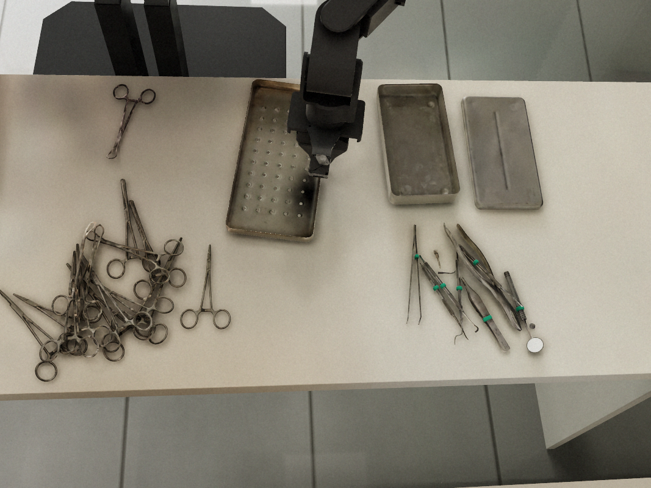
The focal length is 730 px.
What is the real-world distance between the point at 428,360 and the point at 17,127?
688mm

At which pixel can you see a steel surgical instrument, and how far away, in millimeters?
[96,282], 982 millimeters

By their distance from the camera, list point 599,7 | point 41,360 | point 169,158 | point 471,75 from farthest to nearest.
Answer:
point 599,7, point 471,75, point 169,158, point 41,360

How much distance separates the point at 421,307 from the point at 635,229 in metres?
0.357

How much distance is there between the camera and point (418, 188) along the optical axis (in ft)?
3.564

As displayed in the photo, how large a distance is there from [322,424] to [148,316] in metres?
0.830

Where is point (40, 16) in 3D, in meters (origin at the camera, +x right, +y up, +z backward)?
(-0.834, 0.666, -2.158)

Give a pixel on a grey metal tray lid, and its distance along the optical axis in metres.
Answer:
(498, 178), 1.092 metres

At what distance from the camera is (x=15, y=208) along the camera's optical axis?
1034mm

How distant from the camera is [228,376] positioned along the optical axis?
947mm

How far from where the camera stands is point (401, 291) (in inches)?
39.93

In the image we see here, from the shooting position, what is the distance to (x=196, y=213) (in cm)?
104.8

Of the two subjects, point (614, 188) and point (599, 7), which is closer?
point (614, 188)

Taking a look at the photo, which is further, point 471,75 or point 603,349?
point 471,75

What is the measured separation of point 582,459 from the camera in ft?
5.541

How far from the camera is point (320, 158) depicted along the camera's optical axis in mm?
923

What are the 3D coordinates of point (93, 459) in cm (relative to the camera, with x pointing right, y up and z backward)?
(-51.2, -47.7, -162.5)

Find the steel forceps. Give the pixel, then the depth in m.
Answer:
(506, 305), 1.001 m

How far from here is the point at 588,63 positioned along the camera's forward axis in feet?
7.267

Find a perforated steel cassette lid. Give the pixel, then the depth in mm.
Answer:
(267, 98), 1142 mm

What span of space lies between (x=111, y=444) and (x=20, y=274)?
2.525ft
